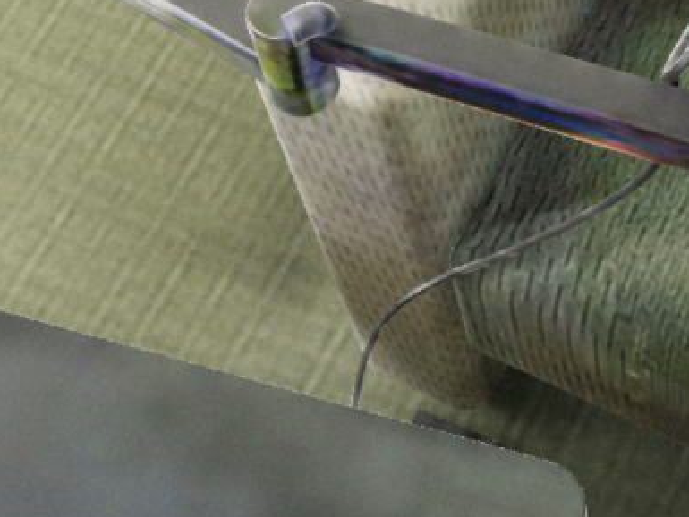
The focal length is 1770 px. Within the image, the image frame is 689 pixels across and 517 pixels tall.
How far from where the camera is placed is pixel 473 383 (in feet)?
4.771

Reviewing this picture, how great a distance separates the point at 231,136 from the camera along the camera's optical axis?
176.7 centimetres

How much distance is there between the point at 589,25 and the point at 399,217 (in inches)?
8.44

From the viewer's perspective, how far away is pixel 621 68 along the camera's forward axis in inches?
48.70

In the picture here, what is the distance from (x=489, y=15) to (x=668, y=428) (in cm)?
32.9

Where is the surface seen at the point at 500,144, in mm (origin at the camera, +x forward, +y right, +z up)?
(1261, 111, 82)

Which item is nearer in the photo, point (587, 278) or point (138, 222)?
point (587, 278)

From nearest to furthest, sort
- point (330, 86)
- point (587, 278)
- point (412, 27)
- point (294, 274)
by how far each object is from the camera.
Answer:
point (412, 27) < point (330, 86) < point (587, 278) < point (294, 274)

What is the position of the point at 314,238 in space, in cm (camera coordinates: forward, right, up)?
(169.8, -2.9, 1.9)

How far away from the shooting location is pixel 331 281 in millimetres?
1674

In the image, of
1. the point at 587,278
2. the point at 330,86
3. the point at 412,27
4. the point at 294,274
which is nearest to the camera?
the point at 412,27

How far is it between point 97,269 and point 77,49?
266 mm

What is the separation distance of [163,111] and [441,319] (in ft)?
1.831

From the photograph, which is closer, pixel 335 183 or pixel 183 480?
pixel 183 480

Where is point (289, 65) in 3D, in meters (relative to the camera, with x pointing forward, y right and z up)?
(0.752, -0.024, 0.082)

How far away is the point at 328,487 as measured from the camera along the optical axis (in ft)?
2.597

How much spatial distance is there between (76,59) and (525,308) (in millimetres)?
788

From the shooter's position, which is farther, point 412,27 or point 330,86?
point 330,86

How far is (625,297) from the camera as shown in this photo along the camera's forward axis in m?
1.170

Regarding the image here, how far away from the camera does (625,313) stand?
117.0 centimetres

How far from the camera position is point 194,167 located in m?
1.758

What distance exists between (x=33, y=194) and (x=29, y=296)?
11.5 cm

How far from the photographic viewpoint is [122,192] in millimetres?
1759
